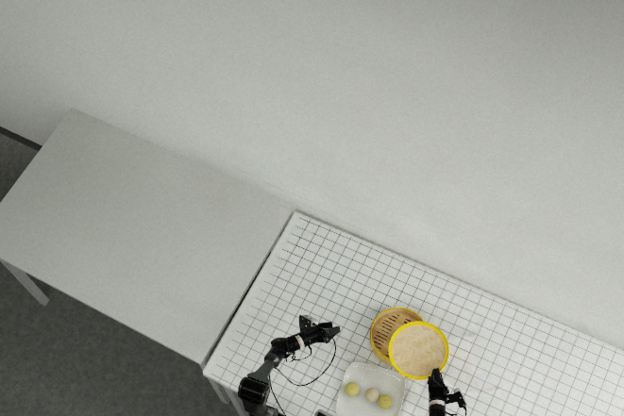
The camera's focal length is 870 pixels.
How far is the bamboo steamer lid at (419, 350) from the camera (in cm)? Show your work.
Real span ≈ 22.1 cm
Opposite edges: (387, 350), (449, 350)
Span in the image = 449 − 387 = 62 px
Distance = focal length × real span / span in the image = 870 × 22.1 / 62 = 310.1 cm
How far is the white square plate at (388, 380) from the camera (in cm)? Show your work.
Real span ≈ 24.0 cm
Opposite edges: (339, 387), (402, 405)
Span in the image = √((402 − 339)² + (405 − 387)²) = 66 px
Distance = focal length × real span / span in the image = 870 × 24.0 / 66 = 316.4 cm
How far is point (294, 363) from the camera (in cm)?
337.8
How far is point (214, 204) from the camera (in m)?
3.748
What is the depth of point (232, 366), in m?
3.403
